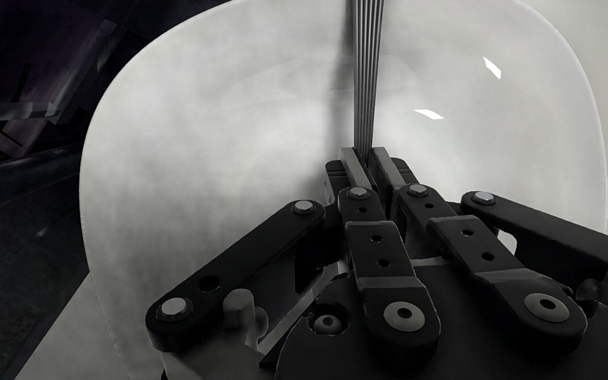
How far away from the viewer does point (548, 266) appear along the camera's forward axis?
105 millimetres

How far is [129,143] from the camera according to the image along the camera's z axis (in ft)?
0.50

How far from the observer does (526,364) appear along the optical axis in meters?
0.07

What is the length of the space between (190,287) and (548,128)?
154mm

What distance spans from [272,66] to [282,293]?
0.306 feet

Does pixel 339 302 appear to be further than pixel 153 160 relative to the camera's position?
No

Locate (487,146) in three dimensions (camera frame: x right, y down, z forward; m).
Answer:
(0.083, -0.020, 0.183)

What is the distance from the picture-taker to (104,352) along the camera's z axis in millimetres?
211

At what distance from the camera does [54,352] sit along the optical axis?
20.9cm

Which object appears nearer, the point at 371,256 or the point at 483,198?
the point at 371,256

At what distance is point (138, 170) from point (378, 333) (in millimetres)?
125

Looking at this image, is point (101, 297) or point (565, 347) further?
point (101, 297)

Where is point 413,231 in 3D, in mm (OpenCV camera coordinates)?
(31, 12, 115)

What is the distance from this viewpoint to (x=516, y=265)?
0.09 m

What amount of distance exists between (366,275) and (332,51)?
0.343 feet

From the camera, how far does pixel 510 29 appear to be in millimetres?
150

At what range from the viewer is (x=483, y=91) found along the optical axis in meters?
0.17
